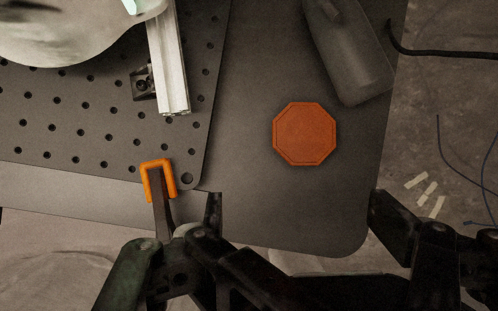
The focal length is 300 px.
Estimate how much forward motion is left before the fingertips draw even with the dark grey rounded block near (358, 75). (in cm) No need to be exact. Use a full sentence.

To be level with the dark grey rounded block near (358, 75), the gripper must still advance 11 cm.

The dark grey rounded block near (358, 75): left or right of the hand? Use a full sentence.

In this image, the dark grey rounded block near (358, 75) sits on the gripper's right.

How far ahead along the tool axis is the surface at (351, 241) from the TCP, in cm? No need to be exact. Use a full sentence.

Looking down the gripper's axis, the fingertips are behind the surface at (351, 241) by 11 cm.

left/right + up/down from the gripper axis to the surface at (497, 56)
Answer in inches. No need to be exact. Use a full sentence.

The in-plane displacement from the gripper axis to the surface at (497, 56) amounts to 5 in to the right and 3 in up.

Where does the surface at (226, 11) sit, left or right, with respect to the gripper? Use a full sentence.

The lateral correction needed for the surface at (226, 11) is to the left.

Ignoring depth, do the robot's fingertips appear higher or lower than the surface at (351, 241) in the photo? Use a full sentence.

In the photo, the robot's fingertips appear higher than the surface at (351, 241).

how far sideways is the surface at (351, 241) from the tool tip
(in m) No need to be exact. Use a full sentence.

Taken left-right from the claw, the surface at (351, 241) is located 0.09 m to the right.

